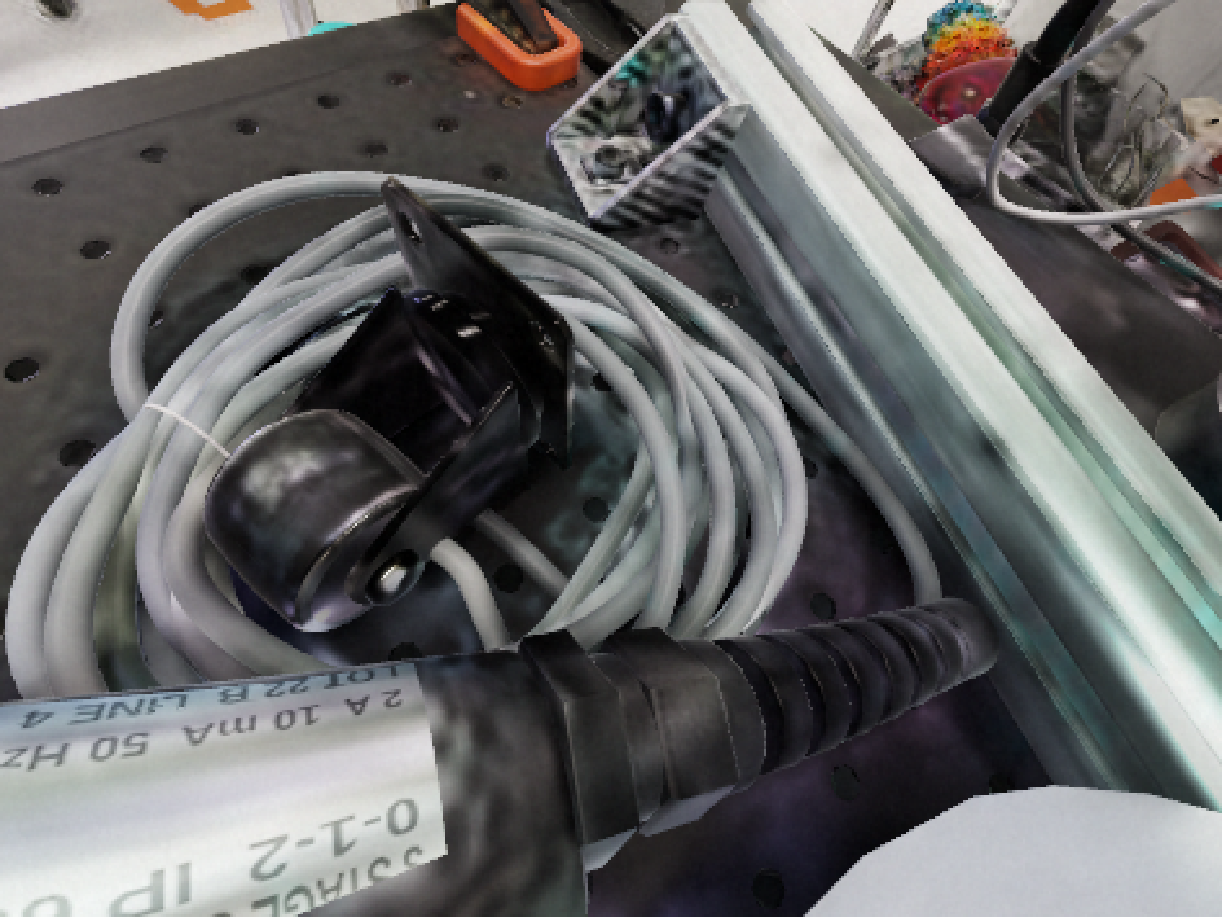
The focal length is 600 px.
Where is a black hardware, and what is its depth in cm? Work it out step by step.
Pixel: (301, 488)
Edge pixels: (301, 628), (508, 269)
Apparent size = √((508 − 301)² + (628 − 269)²) = 414 px
Real size ≈ 6.6 cm
Distance = focal length × real size ÷ apparent size = 600 × 6.6 ÷ 414 = 9.6 cm
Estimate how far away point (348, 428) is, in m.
0.101
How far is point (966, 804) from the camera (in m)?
0.081
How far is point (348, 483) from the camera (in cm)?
9.3
